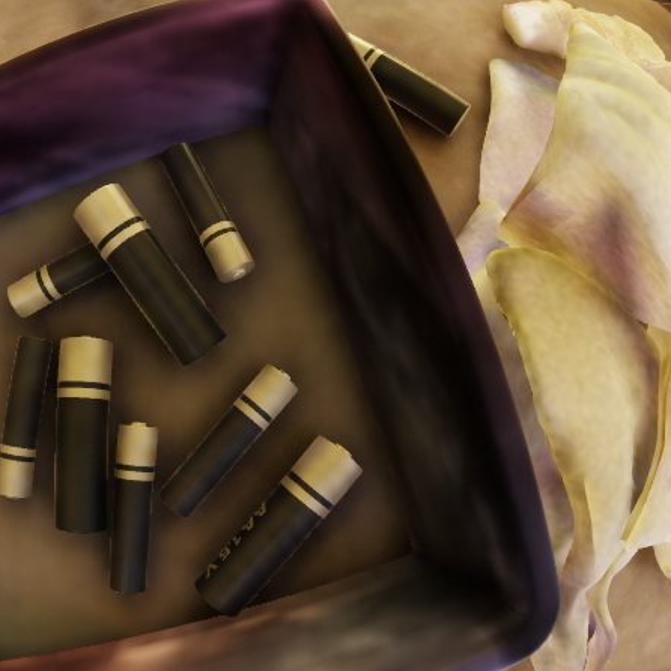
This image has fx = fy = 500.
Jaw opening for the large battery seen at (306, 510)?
0.013m.
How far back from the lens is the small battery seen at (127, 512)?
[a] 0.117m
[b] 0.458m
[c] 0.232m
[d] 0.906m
[a]
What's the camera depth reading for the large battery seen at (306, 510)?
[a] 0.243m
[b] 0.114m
[b]
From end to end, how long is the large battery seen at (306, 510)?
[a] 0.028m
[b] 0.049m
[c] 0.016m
[b]
